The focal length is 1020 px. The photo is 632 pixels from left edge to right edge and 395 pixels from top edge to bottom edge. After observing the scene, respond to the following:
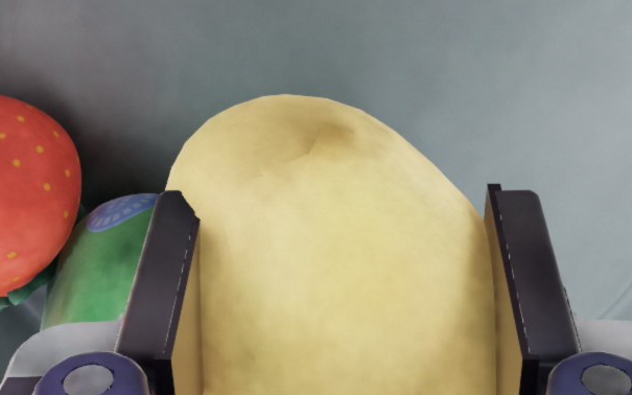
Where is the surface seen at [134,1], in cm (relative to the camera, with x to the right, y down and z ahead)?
(-4.3, -4.6, 24.3)

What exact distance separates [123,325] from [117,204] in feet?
0.453

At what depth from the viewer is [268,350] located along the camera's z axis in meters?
0.129

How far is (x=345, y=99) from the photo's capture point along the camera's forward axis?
0.249 meters

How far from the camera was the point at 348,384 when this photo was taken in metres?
0.128

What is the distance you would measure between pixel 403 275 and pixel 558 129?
0.126 metres

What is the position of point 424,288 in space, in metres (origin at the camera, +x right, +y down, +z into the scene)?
(0.014, 0.012, 0.130)

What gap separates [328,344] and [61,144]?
0.145 metres

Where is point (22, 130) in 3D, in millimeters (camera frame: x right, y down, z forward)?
(-70, -16, 247)

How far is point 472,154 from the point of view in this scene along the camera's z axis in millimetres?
252

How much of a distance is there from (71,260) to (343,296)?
13.9 centimetres

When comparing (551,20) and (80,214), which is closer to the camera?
(551,20)

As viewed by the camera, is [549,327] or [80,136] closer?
[549,327]

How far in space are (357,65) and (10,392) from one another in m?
0.146

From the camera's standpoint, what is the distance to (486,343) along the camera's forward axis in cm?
13.4

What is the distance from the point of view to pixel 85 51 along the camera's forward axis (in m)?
0.254

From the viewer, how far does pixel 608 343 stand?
0.118 metres

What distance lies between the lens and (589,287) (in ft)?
0.888

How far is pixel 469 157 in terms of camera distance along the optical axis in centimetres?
25.2

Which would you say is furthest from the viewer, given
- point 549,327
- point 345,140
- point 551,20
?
point 551,20

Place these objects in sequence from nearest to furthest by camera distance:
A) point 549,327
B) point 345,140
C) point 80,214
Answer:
point 549,327 < point 345,140 < point 80,214

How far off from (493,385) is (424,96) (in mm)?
120

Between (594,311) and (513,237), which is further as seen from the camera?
(594,311)
